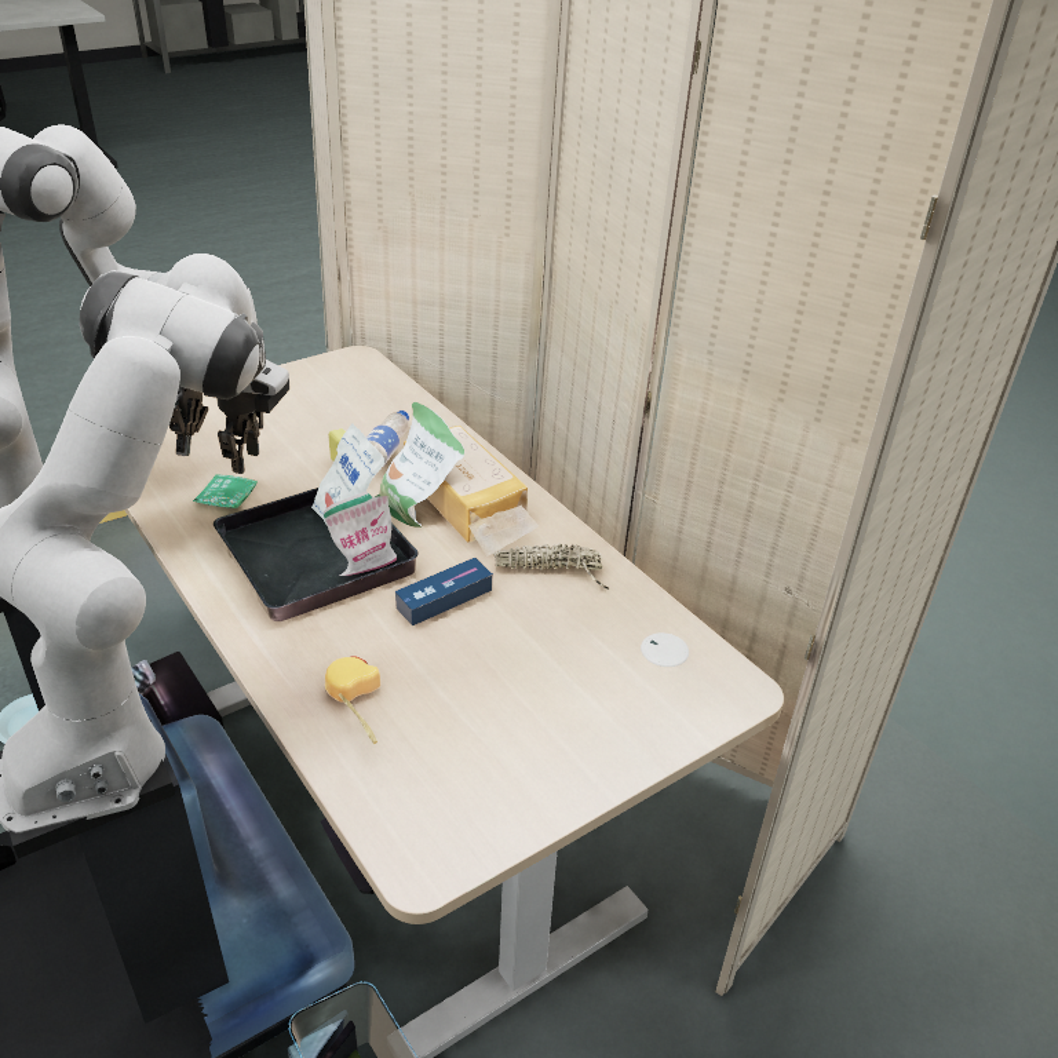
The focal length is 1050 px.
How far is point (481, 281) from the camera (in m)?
2.378
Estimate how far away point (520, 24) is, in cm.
205.2
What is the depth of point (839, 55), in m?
1.548
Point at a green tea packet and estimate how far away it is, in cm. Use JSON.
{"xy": [230, 485], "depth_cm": 200.2}
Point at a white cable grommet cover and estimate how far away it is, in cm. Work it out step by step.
Location: (661, 644)
Endpoints: (640, 649), (688, 649)
Span in pixels = 688 - 640 = 48 px
True span ≈ 7.7 cm
Distance = focal length · true span / span in pixels = 1050 · 7.7 / 48 = 168.4 cm
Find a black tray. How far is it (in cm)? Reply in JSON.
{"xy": [273, 551], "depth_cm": 185.5}
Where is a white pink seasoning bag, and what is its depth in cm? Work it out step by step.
Location: (350, 521)
Endpoints: (333, 541), (391, 524)
Span in pixels = √((391 - 333)² + (541 - 524)²) = 60 px
True span ≈ 10.2 cm
Distance = focal length · true span / span in pixels = 1050 · 10.2 / 60 = 178.5 cm
